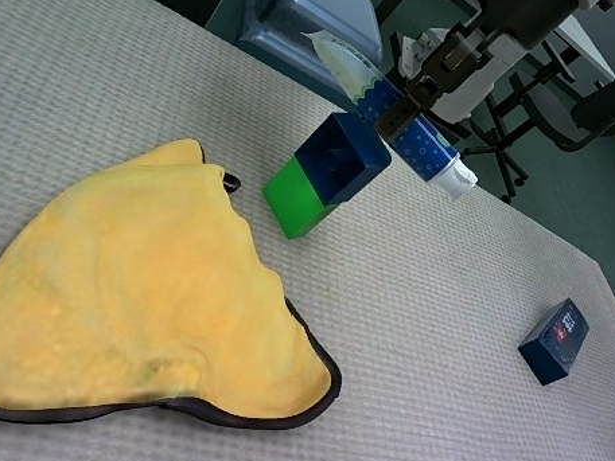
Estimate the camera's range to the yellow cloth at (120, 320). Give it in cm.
34.3

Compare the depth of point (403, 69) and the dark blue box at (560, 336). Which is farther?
point (403, 69)

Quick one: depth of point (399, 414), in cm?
48.6

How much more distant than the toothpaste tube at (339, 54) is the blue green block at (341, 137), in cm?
8.1

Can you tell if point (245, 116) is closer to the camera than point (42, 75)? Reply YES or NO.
NO.

